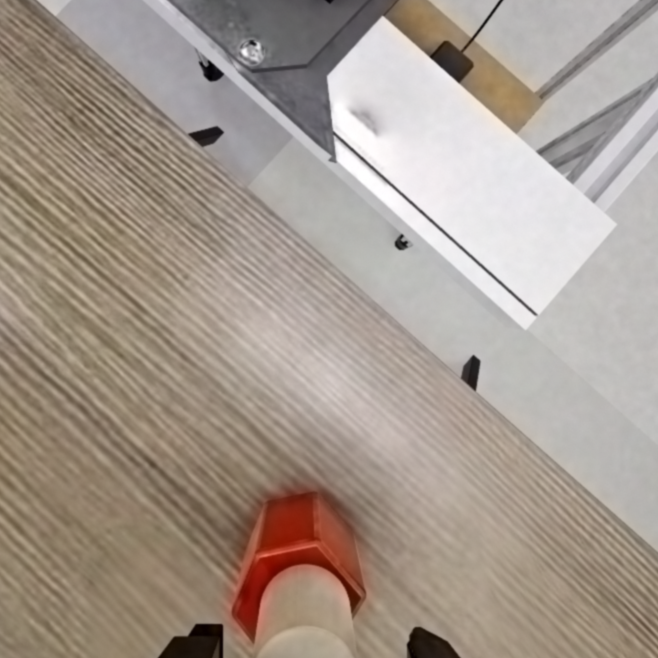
* **the red hexagonal block @ (304, 515) depth estimate:** 18.3 centimeters
* **depth to the surface at (301, 581):** 15.5 centimeters
* **the surface at (272, 458) observed depth:** 20.3 centimeters
* **point-to-point distance the surface at (267, 531)–the red hexagonal block @ (304, 515):** 1.5 centimeters
* **distance camera to the surface at (267, 531):** 17.6 centimeters
* **the surface at (319, 434) distance to camera:** 20.3 centimeters
* **the surface at (650, 83) distance from viewpoint:** 23.7 centimeters
